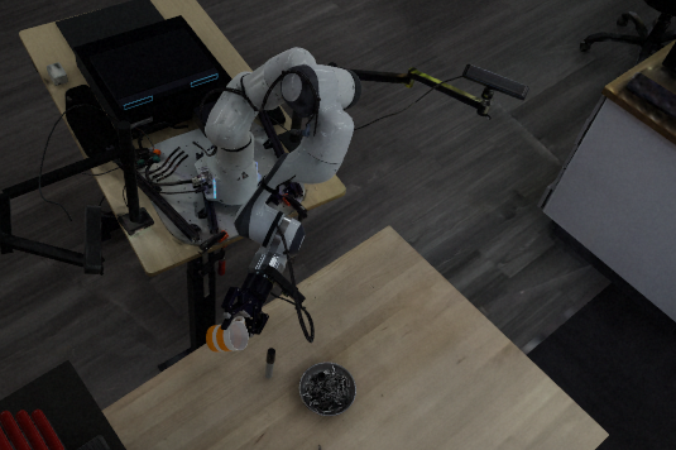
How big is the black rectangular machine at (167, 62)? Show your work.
True span ≈ 35.8 cm
Opposite edges: (105, 83), (202, 51)
Apparent span = sqrt((202 - 105)^2 + (83 - 51)^2) = 102 px
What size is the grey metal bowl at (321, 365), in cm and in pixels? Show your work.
True span ≈ 14.8 cm
Opposite edges: (298, 388), (356, 388)
Apparent span = 356 - 298 = 58 px
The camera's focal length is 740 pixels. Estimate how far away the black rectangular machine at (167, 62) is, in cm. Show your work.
Depth = focal length * true span / apparent span = 740 * 35.8 / 102 = 259.7 cm
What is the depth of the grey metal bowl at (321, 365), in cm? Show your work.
Depth = focal length * true span / apparent span = 740 * 14.8 / 58 = 188.8 cm
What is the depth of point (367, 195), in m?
3.462
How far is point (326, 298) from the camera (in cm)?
208.3
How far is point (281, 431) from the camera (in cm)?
182.9
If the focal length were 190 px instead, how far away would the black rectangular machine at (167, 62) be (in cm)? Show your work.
Depth = focal length * true span / apparent span = 190 * 35.8 / 102 = 66.7 cm
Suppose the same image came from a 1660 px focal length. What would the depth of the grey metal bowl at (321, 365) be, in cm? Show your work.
Depth = focal length * true span / apparent span = 1660 * 14.8 / 58 = 423.6 cm
